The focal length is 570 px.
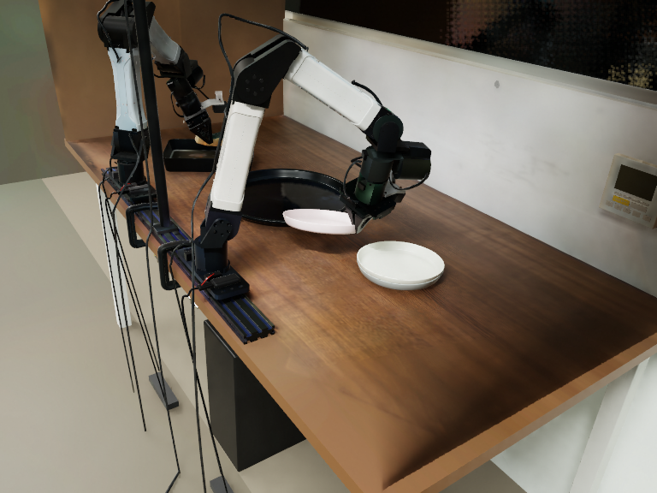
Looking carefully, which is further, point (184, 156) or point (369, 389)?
point (184, 156)

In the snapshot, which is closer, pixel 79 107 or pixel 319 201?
pixel 319 201

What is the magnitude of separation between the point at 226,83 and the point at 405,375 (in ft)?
4.963

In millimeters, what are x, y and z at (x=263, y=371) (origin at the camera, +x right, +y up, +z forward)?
(-105, -202, 921)

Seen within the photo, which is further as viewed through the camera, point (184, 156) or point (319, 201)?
point (184, 156)

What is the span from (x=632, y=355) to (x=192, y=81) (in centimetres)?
131.7

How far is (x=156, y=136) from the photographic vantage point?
1.196m

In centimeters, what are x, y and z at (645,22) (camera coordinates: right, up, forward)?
(61.8, 43.6, 111.5)

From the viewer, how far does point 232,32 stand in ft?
6.696

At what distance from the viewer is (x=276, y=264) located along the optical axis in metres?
1.226

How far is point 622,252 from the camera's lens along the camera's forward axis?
1223 mm

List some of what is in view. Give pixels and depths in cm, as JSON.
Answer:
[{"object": "pale pink plate", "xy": [309, 224], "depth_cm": 117.3}]

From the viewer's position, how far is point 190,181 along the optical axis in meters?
1.616

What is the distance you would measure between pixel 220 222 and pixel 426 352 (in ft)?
1.413

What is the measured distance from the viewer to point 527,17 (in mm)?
1326

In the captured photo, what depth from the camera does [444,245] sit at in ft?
4.415

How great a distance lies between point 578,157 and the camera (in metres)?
1.257

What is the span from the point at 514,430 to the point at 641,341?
375 millimetres
